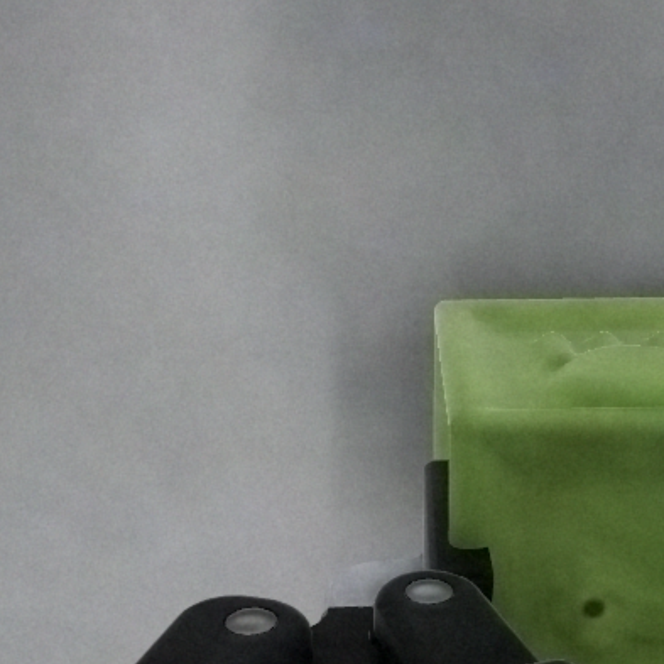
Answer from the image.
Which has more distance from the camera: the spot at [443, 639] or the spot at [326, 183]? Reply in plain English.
Between the spot at [326, 183] and the spot at [443, 639], the object deeper in the scene is the spot at [326, 183].

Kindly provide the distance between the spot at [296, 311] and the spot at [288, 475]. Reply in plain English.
A straight line from the spot at [296, 311] to the spot at [288, 475] would be 3.2 cm long.

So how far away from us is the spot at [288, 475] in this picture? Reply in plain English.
The range from the camera to the spot at [288, 475] is 21.9 cm.

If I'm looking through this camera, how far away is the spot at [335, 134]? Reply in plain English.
The picture puts the spot at [335, 134] at a depth of 20.2 cm.

